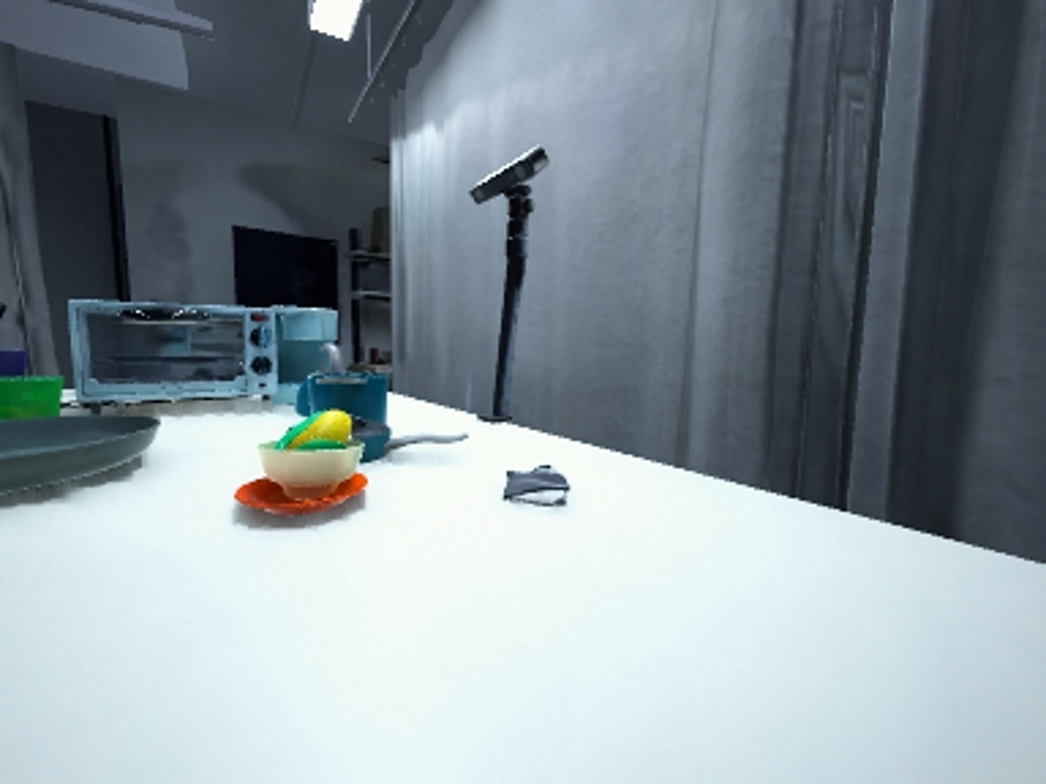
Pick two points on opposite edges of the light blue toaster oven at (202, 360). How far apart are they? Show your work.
True size ≈ 17.3 cm
Edges: (202, 304), (202, 396)
Size in pixels = 396 - 304 = 92 px
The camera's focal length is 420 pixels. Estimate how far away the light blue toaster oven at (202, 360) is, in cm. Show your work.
Distance from the camera = focal length * true size / size in pixels = 420 * 17.3 / 92 = 79.0 cm
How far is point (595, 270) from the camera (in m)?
1.123
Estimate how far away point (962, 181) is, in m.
0.550
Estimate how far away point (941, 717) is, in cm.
13.3
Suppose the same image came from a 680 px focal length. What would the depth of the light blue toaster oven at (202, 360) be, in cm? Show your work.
Distance from the camera = focal length * true size / size in pixels = 680 * 17.3 / 92 = 127.9 cm
